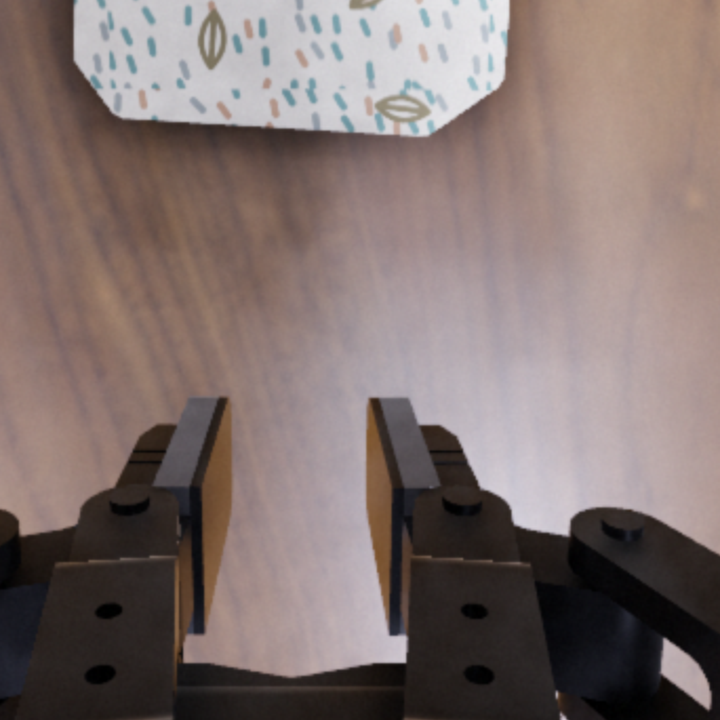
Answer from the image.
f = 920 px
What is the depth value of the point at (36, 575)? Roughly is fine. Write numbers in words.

eleven centimetres

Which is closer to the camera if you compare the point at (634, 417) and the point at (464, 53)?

the point at (464, 53)

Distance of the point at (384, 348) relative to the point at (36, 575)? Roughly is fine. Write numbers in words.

twelve centimetres

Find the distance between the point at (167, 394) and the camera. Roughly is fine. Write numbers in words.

twenty-one centimetres

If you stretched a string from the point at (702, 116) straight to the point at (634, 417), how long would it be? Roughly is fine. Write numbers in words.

seven centimetres

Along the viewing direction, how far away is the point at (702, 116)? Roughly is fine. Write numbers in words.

twenty-one centimetres

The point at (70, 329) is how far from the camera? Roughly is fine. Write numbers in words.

twenty-one centimetres

